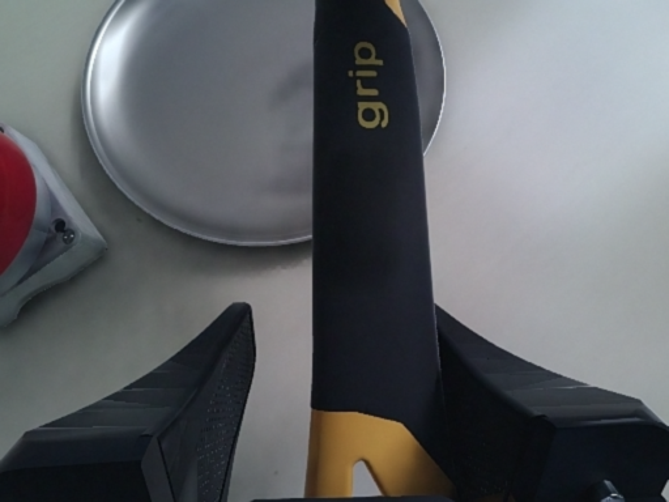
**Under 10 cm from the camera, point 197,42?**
No

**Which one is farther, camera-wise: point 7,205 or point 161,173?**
Point 161,173

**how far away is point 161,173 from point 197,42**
About 8.9 cm

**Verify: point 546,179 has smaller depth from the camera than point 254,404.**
No

